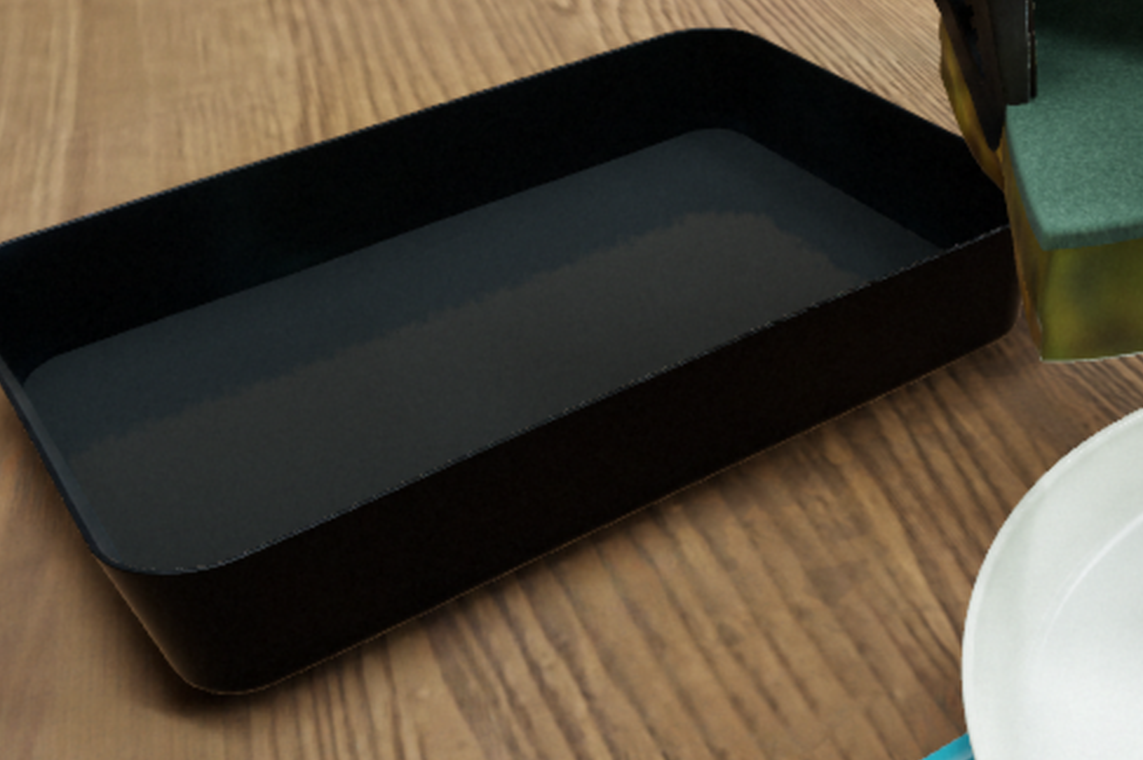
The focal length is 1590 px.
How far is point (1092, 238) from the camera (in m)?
0.26
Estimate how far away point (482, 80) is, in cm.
64.8
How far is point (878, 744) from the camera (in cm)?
34.1
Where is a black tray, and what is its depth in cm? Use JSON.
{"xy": [693, 216], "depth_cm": 52.5}
